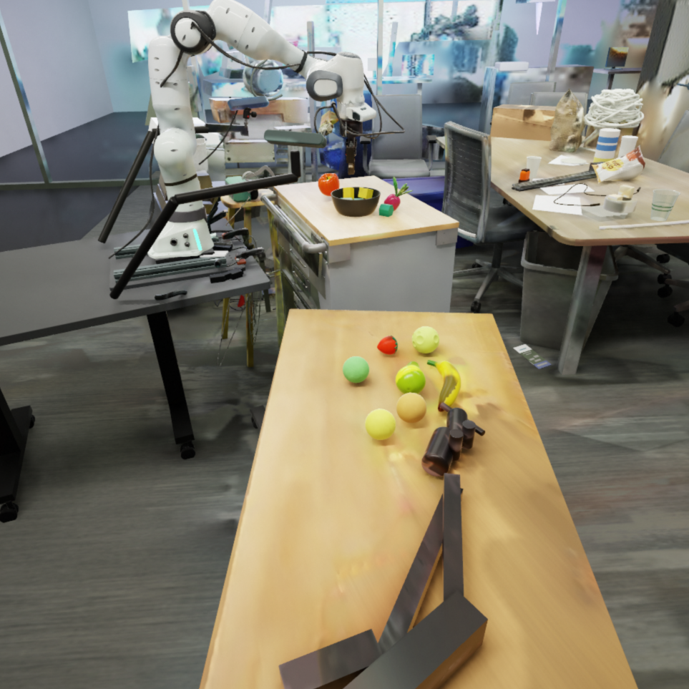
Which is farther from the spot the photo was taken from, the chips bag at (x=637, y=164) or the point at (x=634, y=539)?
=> the chips bag at (x=637, y=164)
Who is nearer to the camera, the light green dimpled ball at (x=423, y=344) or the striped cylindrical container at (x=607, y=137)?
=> the light green dimpled ball
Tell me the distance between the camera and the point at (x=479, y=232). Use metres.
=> 2.76 m
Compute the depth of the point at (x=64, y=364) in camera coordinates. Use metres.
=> 2.61 m
